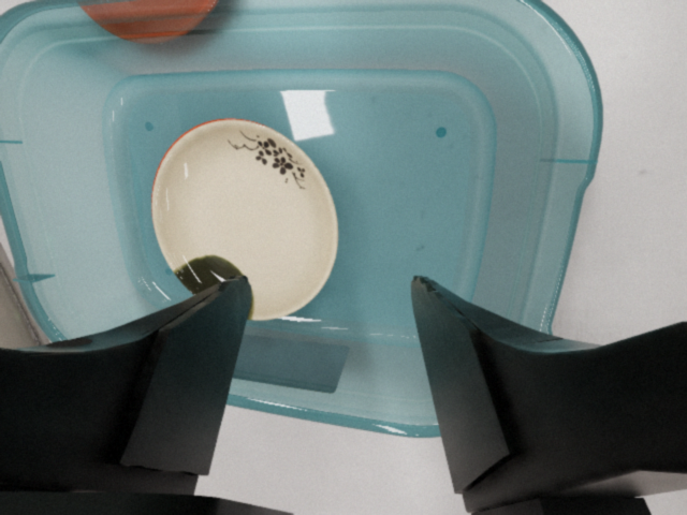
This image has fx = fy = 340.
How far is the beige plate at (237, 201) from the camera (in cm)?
25.7
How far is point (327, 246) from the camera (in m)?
0.241
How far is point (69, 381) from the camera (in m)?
0.060
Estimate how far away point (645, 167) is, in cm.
21.5
